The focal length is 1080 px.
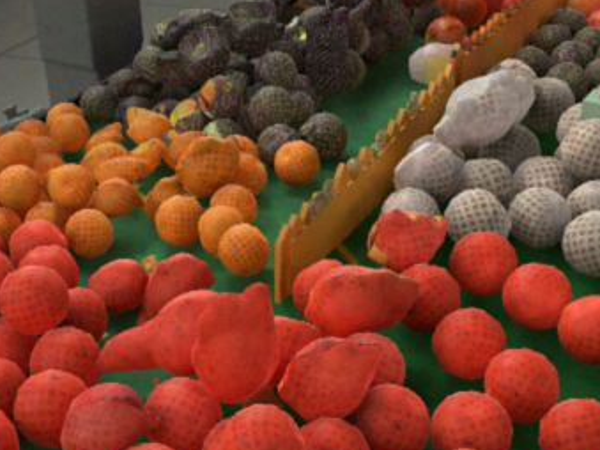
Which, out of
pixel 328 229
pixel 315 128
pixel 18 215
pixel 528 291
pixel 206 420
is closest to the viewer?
pixel 206 420

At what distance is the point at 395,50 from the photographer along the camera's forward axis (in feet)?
7.04

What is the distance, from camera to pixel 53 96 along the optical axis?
2379 millimetres

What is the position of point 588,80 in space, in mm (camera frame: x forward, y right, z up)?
(1869, 479, 240)

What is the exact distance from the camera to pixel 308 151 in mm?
1638

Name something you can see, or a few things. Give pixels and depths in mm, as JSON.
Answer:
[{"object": "red fruit", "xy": [91, 429], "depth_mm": 1041}, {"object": "orange netted fruit", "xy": [192, 169], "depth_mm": 1534}]

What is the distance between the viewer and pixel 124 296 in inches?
53.21

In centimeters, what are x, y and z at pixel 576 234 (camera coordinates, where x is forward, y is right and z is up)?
(143.4, 35.3, -1.3)

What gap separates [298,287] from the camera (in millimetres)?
1315

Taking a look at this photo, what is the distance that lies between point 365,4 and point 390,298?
877 mm

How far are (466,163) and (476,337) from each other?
0.39 metres

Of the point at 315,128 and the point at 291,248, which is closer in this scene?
the point at 291,248

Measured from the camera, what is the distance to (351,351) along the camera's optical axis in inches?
43.53

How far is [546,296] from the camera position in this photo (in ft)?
4.33

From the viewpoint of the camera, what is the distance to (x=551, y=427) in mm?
1130

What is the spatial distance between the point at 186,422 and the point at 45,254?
15.70 inches

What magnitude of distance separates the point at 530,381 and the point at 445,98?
0.66 meters

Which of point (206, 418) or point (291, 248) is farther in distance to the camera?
point (291, 248)
